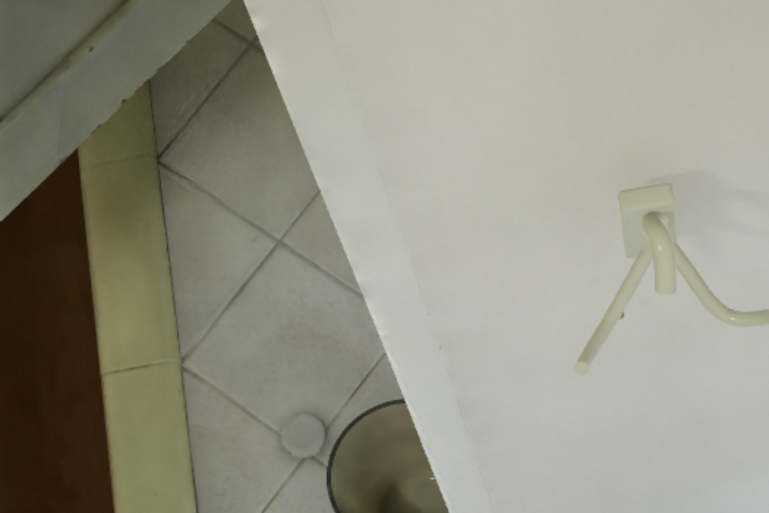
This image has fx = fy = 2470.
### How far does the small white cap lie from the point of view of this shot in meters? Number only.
1.64

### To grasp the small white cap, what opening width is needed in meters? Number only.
0.03

